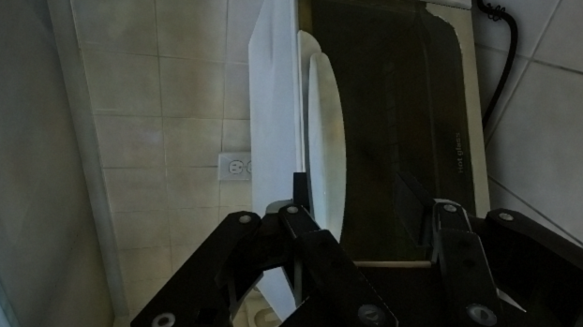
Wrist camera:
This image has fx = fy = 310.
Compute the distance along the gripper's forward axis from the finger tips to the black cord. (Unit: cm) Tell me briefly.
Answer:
Looks like 14.3 cm.
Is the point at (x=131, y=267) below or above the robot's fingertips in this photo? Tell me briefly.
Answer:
The point at (x=131, y=267) appears below the robot's fingertips in the photo.
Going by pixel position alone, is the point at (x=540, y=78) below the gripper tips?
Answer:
No.
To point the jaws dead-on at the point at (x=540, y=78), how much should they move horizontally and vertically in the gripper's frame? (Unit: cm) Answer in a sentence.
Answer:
It's 17.7 cm right and 4.4 cm up.
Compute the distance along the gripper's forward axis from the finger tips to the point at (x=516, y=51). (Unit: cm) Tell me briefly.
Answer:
Looks like 14.4 cm.
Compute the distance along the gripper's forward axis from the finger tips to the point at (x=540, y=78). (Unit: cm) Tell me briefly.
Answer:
Looks like 11.5 cm.
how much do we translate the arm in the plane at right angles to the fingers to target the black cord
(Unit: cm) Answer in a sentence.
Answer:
Move 16.6 cm right and 6.6 cm up.
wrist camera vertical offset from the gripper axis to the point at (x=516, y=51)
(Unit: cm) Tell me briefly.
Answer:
Approximately 6.5 cm up.
